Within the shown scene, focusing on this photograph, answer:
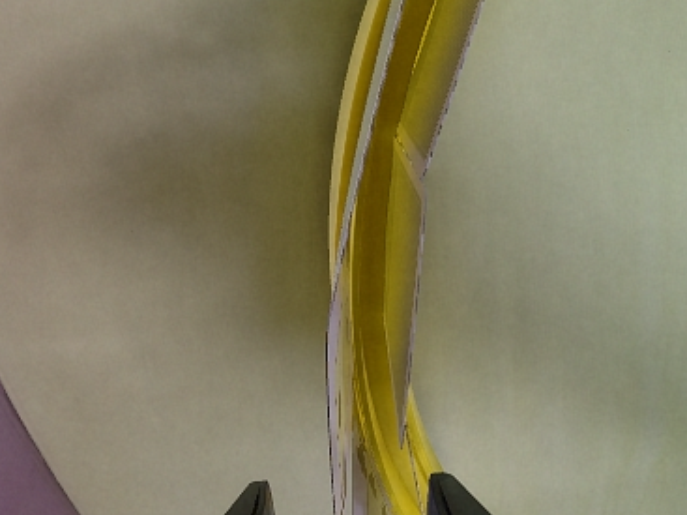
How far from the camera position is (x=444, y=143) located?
19.3 cm

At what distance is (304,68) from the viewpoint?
182 millimetres

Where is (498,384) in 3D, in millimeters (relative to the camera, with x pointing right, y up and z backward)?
(69, -56, -231)

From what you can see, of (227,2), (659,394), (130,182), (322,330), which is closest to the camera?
(227,2)

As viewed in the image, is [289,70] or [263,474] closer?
[289,70]

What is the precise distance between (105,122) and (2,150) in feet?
0.156

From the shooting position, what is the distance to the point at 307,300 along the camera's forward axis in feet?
0.700

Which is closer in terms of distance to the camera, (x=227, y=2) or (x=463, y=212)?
(x=227, y=2)

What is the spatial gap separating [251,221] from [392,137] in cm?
6.2

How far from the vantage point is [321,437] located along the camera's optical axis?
0.238m

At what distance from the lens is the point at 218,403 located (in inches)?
9.03

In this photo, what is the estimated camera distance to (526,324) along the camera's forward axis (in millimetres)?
221

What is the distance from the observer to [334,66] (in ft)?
0.599

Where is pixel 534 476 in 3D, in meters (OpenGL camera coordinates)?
(0.098, -0.112, -0.254)

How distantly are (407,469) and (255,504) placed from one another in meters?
0.156

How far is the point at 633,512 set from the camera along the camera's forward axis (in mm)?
271

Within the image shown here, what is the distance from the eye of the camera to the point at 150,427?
0.233 metres

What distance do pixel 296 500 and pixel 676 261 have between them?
21.3cm

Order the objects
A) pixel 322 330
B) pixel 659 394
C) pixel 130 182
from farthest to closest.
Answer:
1. pixel 659 394
2. pixel 322 330
3. pixel 130 182

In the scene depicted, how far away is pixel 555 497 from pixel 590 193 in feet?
0.545

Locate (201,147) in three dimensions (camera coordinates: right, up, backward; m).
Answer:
(-0.051, 0.040, -0.191)

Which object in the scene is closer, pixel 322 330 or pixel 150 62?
pixel 150 62

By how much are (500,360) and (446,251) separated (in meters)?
0.057
